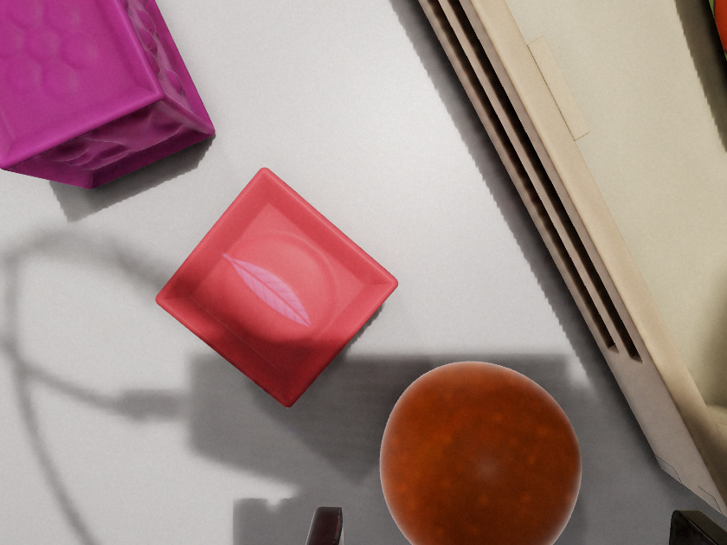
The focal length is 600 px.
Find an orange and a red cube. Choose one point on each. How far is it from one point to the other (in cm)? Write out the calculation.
Orange: pixel (516, 471), depth ≈ 17.7 cm
Red cube: pixel (255, 264), depth ≈ 18.2 cm
Gap in the image plane ≈ 10.0 cm
Depth gap = 18.2 - 17.7 = 0.5 cm
Total distance = √(gap in the image plane² + depth gap²) = √(10.0² + 0.5²) = 10.0 cm
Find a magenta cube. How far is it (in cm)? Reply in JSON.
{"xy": [90, 105], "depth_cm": 17.4}
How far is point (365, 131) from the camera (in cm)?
22.6
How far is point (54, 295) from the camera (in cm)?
23.5
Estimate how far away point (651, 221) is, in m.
0.227
